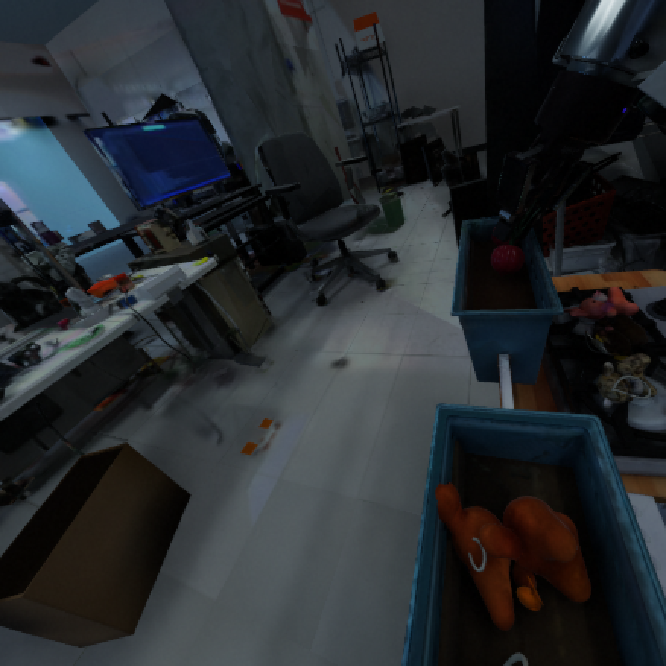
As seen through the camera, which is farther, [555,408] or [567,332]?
[567,332]

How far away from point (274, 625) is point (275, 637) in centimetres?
2.2

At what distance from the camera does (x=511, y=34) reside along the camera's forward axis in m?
0.275

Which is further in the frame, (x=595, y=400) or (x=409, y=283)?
(x=409, y=283)

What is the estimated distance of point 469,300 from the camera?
332 mm

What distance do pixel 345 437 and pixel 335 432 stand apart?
0.051 meters

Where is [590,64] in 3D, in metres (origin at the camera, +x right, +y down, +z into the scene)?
(0.229, -0.239, 0.187)

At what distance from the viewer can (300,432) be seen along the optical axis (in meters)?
1.235

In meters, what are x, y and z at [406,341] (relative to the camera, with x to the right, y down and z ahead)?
(0.384, 0.014, 1.378)

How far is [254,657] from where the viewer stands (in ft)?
2.680

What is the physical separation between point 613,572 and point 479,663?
0.078m

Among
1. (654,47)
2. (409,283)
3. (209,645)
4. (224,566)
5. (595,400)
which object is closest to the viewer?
(654,47)

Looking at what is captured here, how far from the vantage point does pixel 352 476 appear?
101.7cm

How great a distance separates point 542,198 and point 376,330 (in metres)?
1.240

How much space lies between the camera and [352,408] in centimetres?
121.9

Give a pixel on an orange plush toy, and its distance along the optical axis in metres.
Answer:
(566, 570), 0.146 metres

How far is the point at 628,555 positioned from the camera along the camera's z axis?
0.412ft

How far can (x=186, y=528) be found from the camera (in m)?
1.139

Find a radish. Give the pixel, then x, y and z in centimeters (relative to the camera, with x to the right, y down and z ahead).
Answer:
[507,263], at (22.7, -9.3, 32.8)
